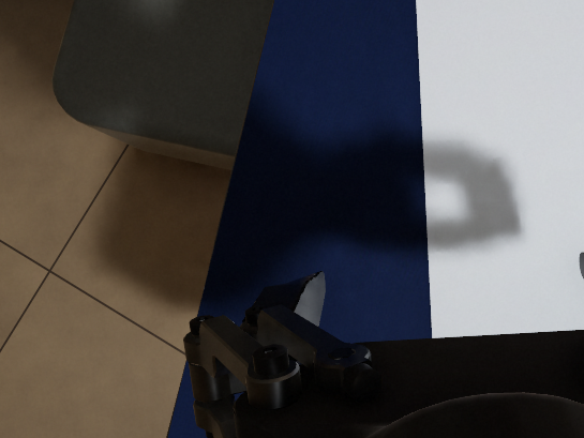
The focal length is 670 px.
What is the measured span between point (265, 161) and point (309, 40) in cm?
5.6

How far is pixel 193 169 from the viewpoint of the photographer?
1.098 meters

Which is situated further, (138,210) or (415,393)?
(138,210)

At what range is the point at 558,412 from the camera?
0.088 meters

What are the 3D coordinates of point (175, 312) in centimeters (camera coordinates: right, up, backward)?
(-17.5, -14.2, -108.3)

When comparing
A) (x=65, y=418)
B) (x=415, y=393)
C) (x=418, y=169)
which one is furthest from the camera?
(x=65, y=418)

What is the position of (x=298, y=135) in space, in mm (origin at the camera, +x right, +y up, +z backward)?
(3, 35, -286)

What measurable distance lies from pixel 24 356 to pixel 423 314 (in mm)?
984

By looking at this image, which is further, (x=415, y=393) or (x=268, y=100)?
(x=268, y=100)

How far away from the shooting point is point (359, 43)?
285mm

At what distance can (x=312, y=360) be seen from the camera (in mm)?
135

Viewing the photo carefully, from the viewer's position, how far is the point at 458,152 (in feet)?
0.888

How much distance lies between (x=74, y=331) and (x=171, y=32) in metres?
0.517

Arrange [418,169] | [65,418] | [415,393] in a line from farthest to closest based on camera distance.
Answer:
[65,418] > [418,169] > [415,393]

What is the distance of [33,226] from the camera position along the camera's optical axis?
114.0 centimetres

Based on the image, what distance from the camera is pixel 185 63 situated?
83.3 centimetres

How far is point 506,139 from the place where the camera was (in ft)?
0.877

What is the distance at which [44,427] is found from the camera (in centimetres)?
110.6

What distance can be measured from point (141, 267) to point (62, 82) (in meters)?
0.342

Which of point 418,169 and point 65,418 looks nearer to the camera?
point 418,169

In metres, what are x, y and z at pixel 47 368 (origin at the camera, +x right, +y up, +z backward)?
(-0.368, -0.229, -1.114)

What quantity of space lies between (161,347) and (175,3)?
0.521 m

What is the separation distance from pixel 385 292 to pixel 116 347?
892 millimetres
